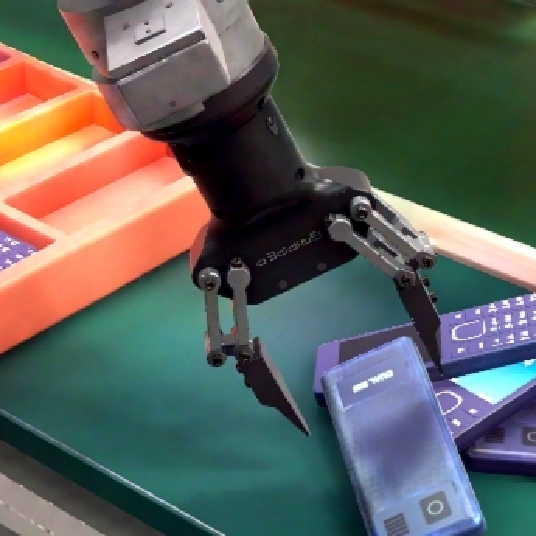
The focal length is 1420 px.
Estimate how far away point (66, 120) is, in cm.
100.3
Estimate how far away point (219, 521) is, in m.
0.714
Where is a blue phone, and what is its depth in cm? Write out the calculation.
Position in the image: (410, 452)
Edge pixels: (349, 475), (452, 435)
Span in the image = sqrt((452 - 349)^2 + (475 - 435)^2) = 110 px
Actual span: about 5.5 cm
Depth = focal length * actual span / span in the image = 1420 * 5.5 / 110 = 71.0 cm
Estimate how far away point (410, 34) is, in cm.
122.2
